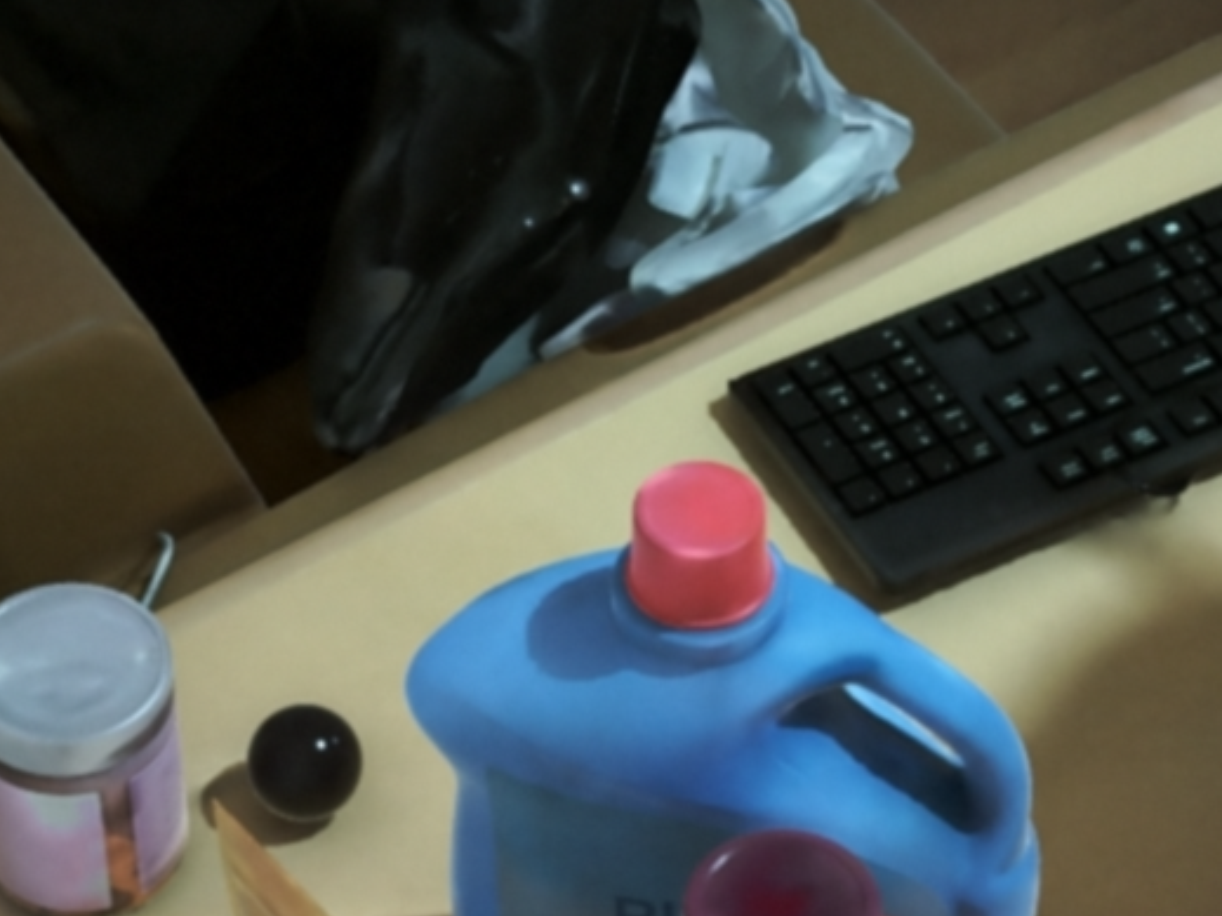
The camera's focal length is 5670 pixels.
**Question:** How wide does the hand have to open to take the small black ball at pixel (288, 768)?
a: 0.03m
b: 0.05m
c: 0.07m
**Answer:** b: 0.05m

